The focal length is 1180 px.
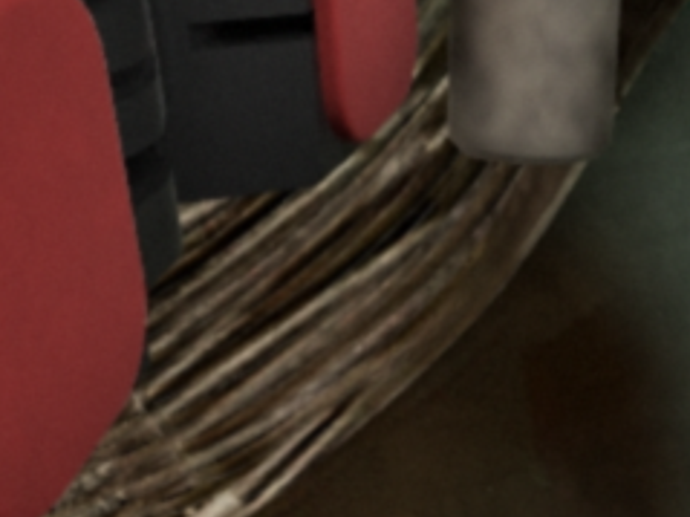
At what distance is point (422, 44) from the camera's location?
0.641 feet

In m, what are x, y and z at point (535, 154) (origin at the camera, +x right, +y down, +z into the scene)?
(0.027, -0.015, 0.164)

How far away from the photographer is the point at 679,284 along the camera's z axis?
0.660 ft

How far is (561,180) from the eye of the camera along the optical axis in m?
0.192

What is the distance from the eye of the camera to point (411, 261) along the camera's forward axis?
8.53 inches

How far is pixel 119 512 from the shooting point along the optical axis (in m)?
0.259

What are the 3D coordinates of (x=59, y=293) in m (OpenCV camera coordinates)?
(-0.019, 0.002, 0.087)

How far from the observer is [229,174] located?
0.450 ft

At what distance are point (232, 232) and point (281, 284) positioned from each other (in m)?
0.013

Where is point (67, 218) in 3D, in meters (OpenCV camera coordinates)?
(-0.019, -0.003, 0.087)

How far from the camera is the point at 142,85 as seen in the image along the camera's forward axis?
0.121m

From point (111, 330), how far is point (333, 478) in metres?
0.160

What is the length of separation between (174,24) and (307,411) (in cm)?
11.6

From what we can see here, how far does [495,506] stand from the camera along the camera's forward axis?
0.771ft

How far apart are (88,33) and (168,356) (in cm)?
15.5

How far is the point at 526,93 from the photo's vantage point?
0.162 metres
